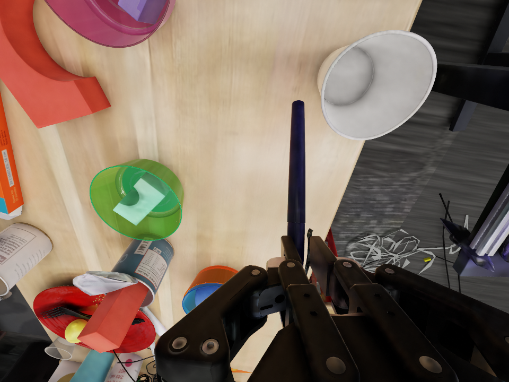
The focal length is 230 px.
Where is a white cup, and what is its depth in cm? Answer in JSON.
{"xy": [402, 71], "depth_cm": 20.2}
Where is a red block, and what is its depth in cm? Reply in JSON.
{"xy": [66, 96], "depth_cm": 24.8}
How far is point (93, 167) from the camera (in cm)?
33.4
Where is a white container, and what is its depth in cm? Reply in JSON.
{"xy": [1, 252], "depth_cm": 35.2}
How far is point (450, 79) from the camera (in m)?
0.670
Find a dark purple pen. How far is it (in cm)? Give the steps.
Pixel: (297, 196)
Opposite edges: (296, 100), (296, 222)
Apparent size = 222 - 100 = 122 px
True size: about 8.9 cm
Distance = focal length * true size / apparent size = 230 * 8.9 / 122 = 16.8 cm
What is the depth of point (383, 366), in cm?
6.8
